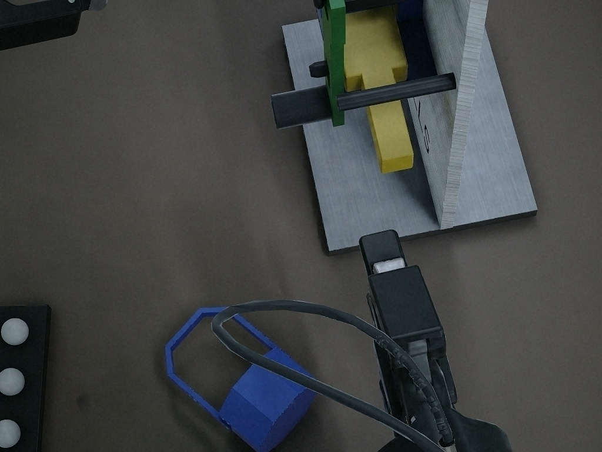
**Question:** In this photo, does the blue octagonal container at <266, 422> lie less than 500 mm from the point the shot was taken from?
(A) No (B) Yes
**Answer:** (A)

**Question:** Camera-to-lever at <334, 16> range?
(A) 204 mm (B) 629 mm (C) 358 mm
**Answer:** (B)

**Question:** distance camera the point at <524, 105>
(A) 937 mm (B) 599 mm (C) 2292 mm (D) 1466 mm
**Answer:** (A)

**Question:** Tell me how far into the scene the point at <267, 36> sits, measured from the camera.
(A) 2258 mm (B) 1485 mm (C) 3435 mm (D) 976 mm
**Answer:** (D)

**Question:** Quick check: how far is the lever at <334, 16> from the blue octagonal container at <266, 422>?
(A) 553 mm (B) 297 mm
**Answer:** (B)

